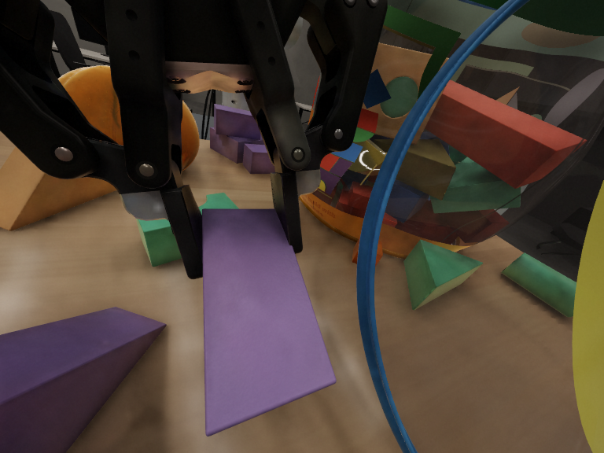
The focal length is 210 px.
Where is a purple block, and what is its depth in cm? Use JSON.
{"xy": [263, 324], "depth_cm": 6.8}
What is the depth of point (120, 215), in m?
0.200
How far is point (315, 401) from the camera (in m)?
0.121
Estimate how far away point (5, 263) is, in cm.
14.0
